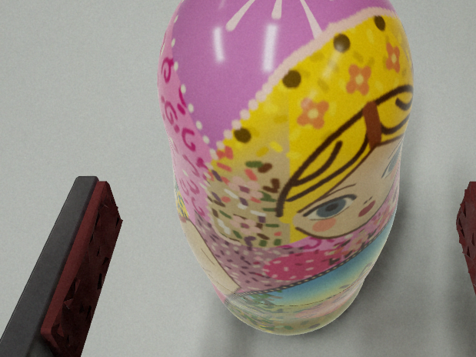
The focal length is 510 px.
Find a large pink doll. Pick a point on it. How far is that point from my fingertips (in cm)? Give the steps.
Where the fingertips would meet: at (288, 202), depth ≈ 13.0 cm
Large pink doll: at (318, 125), depth ≈ 10.5 cm
Forward = object depth - fingertip depth = 10.5 - 13.0 = -2.5 cm
Right of the fingertips ≈ 0.7 cm
Down from the fingertips ≈ -1.8 cm
Total distance = sqrt(forward^2 + right^2 + down^2) = sqrt((-2.5)^2 + 0.7^2 + (-1.8)^2) = 3.2 cm
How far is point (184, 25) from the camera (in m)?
0.110
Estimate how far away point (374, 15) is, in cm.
10.9
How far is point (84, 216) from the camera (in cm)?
11.6
